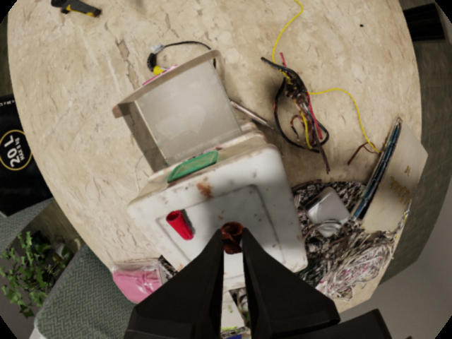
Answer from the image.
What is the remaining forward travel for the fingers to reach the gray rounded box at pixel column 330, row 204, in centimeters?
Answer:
I'd say 13.9 cm.
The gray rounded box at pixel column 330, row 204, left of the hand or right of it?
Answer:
For the gray rounded box at pixel column 330, row 204, it's right.
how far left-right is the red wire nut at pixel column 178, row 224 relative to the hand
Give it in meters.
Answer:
It's 0.038 m to the left.
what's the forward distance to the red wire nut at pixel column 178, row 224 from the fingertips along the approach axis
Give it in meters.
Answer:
I'd say 0.014 m.
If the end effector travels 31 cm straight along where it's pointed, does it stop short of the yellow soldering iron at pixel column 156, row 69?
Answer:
no
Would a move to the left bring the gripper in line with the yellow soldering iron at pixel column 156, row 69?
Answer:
yes
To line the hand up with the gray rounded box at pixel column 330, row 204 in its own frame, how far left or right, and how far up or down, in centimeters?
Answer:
Aligning the claw with the gray rounded box at pixel column 330, row 204 in the gripper frame takes 16.6 cm to the right and 7.6 cm down.
